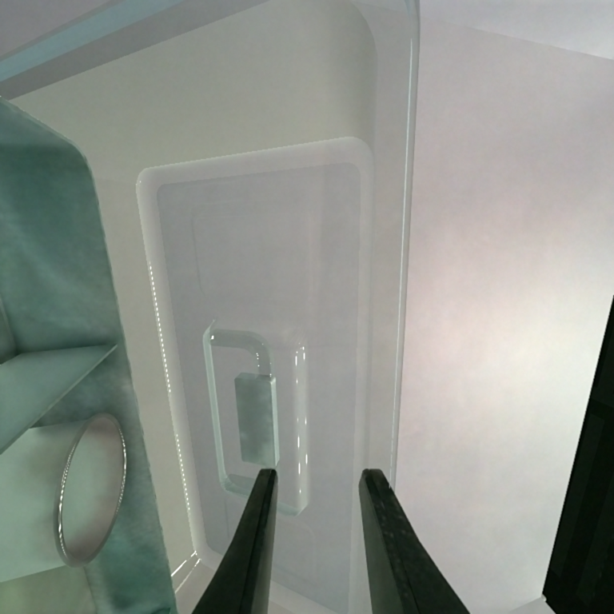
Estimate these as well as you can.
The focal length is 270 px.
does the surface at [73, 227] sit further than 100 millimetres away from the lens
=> yes
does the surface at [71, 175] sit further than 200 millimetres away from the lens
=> no
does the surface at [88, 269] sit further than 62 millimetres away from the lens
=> yes
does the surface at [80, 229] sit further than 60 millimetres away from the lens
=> yes
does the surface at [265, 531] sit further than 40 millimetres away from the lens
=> yes
